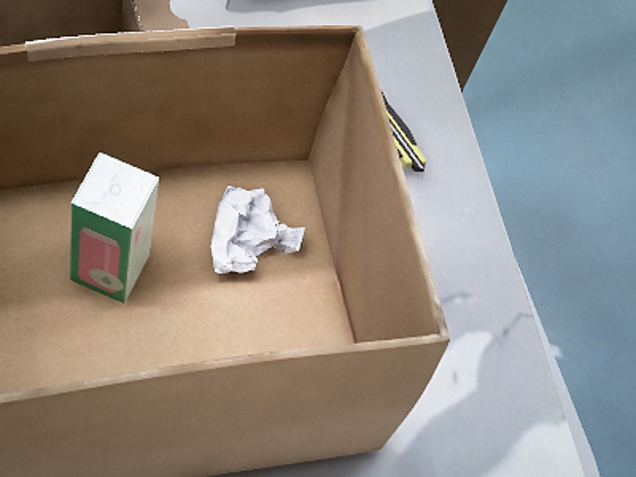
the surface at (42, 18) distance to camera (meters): 1.7
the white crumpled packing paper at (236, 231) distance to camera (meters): 1.6
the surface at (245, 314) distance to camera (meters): 1.6
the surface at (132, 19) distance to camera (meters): 1.6
